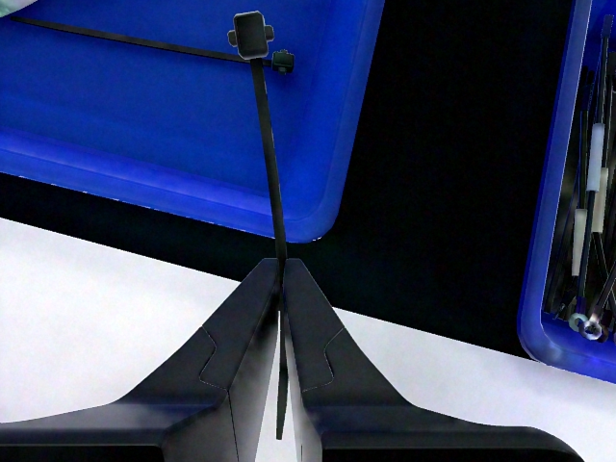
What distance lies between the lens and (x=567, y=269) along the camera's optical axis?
18.5cm

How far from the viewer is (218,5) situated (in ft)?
0.639

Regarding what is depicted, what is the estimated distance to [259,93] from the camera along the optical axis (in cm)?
11.0

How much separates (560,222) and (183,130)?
0.549 ft

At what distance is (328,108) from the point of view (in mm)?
176

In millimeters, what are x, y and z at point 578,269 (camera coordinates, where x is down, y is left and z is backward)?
(16, -110, -178)

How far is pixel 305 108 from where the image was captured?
0.193 m

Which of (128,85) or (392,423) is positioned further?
(128,85)

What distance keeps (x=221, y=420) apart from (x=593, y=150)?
19.0 centimetres

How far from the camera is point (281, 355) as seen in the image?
126mm

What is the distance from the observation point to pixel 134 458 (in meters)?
0.046

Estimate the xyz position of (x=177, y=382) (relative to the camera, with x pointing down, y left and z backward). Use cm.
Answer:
(2.4, 2.1, -7.0)

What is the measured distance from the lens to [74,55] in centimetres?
18.2

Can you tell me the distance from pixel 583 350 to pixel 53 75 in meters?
0.239

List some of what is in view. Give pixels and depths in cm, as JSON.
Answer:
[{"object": "cable tie", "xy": [251, 32], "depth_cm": 10.3}]

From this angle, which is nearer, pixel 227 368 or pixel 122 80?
pixel 227 368

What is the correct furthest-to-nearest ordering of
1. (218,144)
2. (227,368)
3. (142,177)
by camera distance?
(218,144), (142,177), (227,368)

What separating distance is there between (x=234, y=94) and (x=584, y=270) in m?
0.162
